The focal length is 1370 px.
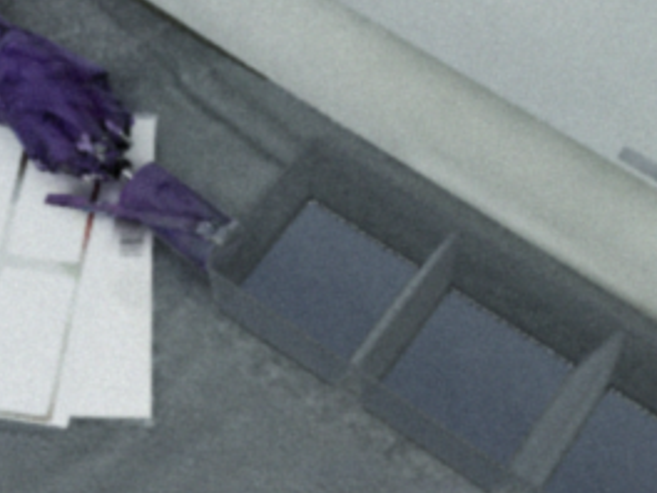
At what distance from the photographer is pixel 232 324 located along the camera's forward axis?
33.82 inches

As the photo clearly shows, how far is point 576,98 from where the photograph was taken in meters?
0.771

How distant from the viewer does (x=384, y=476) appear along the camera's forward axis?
0.824 meters

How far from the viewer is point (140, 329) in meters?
0.845

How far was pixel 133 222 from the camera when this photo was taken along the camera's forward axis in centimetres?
88.4

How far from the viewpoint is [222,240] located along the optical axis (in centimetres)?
83.8

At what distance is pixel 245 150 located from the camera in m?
0.928

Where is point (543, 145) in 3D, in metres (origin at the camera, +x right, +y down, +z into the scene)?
(0.127, -0.061, 0.850)

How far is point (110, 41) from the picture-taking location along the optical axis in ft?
3.148

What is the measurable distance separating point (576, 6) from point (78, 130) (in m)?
0.316

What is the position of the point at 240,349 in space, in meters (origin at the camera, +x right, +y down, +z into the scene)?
(-0.055, 0.064, 0.851)
